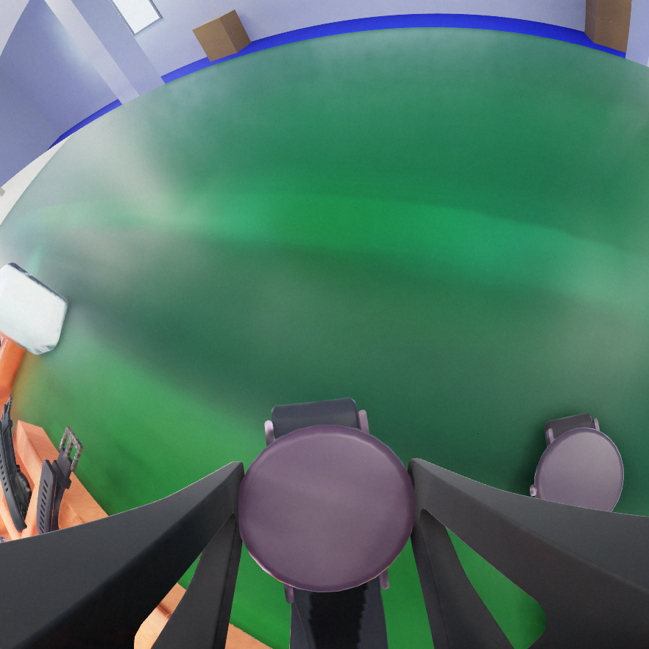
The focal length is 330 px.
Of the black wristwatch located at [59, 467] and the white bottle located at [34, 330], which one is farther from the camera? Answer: the white bottle
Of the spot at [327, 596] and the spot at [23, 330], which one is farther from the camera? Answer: the spot at [23, 330]
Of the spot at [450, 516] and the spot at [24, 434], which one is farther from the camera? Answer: the spot at [24, 434]
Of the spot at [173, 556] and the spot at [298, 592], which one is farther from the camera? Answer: the spot at [298, 592]
